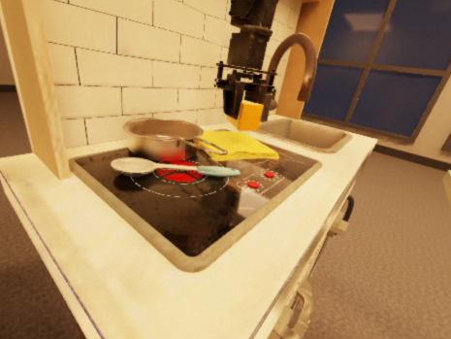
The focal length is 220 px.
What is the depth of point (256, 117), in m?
0.303
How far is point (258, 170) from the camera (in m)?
0.270
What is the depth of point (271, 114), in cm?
66.2
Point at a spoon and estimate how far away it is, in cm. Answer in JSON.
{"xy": [139, 165], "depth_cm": 23.0}
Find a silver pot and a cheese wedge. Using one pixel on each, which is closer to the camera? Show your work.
Silver pot: at (144, 143), depth ≈ 24.3 cm
Cheese wedge: at (251, 112), depth ≈ 29.4 cm
Compare the depths: 24.3 < 29.4
Closer to the camera: silver pot
